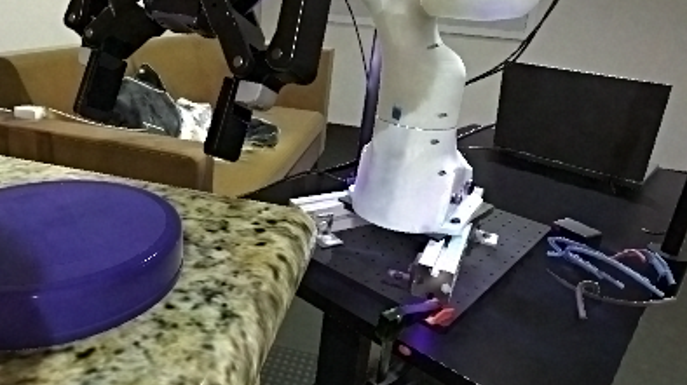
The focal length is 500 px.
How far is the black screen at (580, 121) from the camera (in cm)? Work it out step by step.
True span ≈ 24.8 cm
Endpoints: (573, 172), (588, 71)
Apparent span = √((588 - 573)² + (172 - 71)²) = 102 px
Distance from the camera = focal length · true span / apparent span = 500 · 24.8 / 102 = 121.6 cm
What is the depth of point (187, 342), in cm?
18.8
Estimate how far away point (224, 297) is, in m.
0.22
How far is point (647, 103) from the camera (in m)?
1.04
